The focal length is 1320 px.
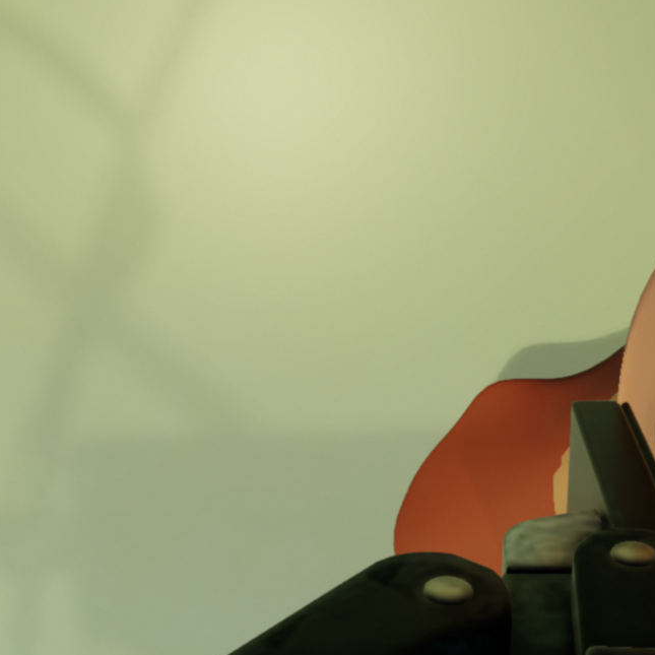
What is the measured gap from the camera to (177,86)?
299 millimetres

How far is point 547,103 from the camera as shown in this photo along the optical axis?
281 mm

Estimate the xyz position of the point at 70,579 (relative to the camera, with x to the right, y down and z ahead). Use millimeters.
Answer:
(-66, 64, 350)

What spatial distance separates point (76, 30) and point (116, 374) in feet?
0.27

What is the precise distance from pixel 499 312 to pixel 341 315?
0.121ft

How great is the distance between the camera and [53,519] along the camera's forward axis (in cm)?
34.5

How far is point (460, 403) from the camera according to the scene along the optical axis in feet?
1.02

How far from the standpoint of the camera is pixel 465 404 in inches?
12.19

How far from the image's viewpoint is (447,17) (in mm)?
280

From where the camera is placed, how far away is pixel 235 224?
307 mm

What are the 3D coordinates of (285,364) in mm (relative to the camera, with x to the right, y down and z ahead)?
(-10, 9, 316)

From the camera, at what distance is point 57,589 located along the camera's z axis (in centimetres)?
35.2

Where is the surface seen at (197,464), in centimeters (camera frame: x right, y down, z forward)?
(-3.2, 3.3, 33.1)

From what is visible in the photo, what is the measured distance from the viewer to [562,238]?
291 millimetres

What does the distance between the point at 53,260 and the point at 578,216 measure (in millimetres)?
126
